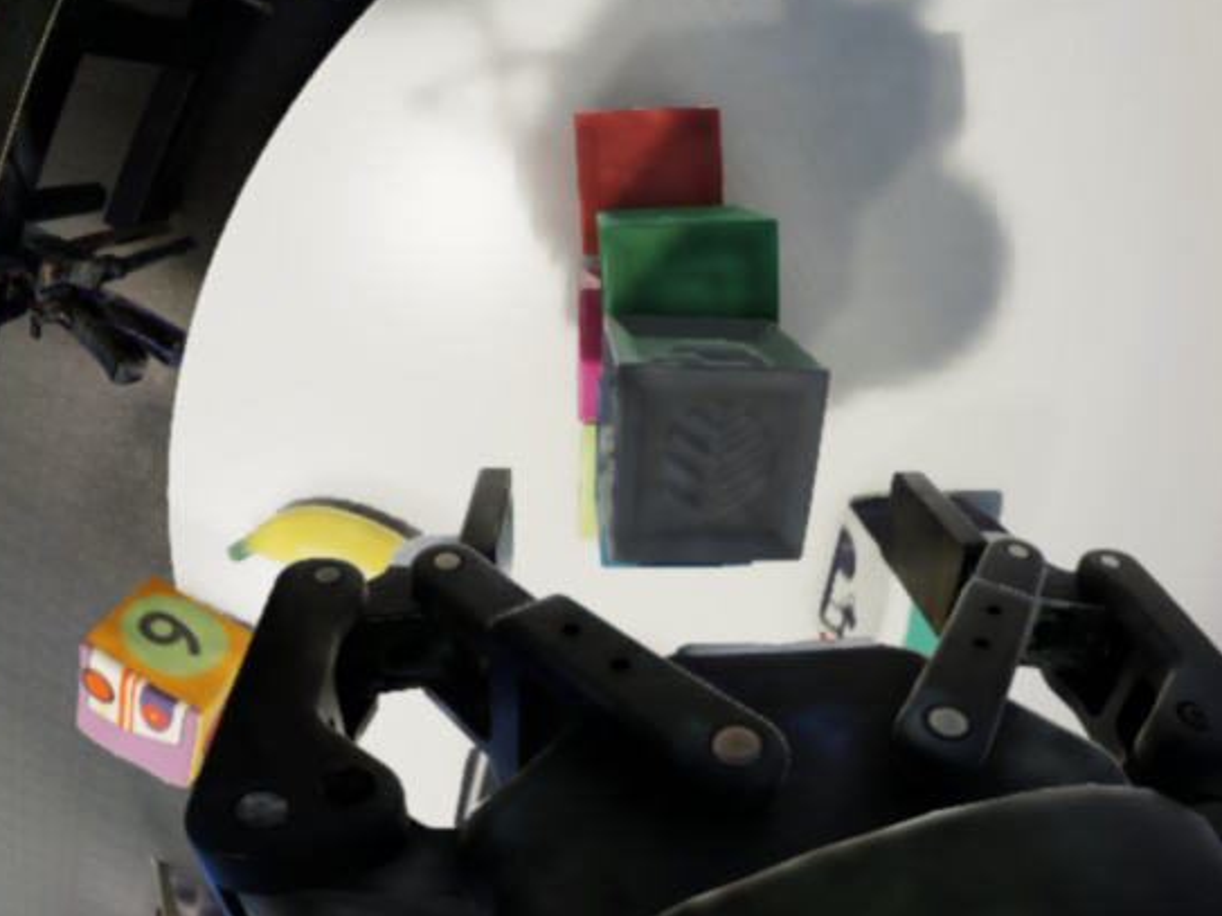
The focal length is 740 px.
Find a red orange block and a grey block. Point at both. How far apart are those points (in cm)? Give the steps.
Red orange block: at (620, 140), depth ≈ 26.4 cm
Grey block: at (683, 390), depth ≈ 18.0 cm
Difference in the image plane ≈ 9.1 cm
Depth difference = 26.4 - 18.0 = 8.4 cm
Straight-line distance = √(difference in the image plane² + depth difference²) = √(9.1² + 8.4²) = 12.4 cm
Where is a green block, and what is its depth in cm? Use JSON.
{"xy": [656, 257], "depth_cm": 22.4}
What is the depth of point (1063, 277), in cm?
32.1
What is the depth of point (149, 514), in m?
1.223
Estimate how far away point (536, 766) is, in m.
0.076
